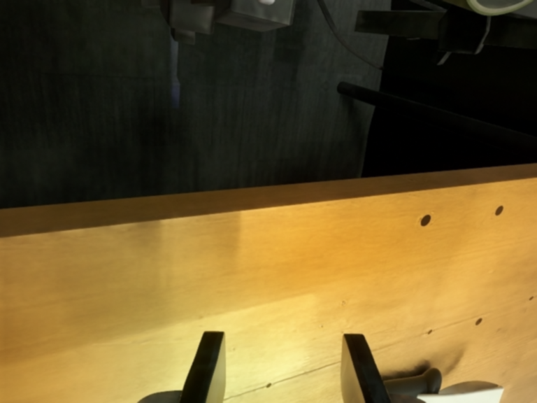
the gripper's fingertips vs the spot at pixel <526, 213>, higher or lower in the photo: lower
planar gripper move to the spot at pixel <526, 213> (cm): right by 21.4; up by 0.3
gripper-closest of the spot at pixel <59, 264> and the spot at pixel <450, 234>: spot at pixel <59, 264>
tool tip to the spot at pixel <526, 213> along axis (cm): 19.5
